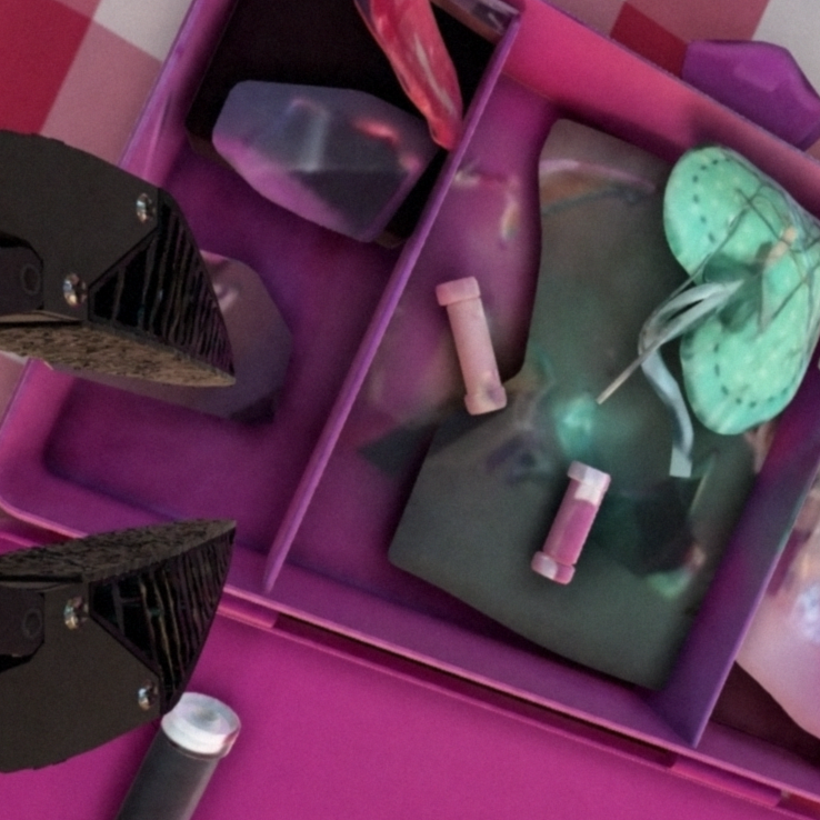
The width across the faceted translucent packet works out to 3.4 cm.
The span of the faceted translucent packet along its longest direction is 5.0 cm.
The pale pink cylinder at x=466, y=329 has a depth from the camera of 27.2 cm.
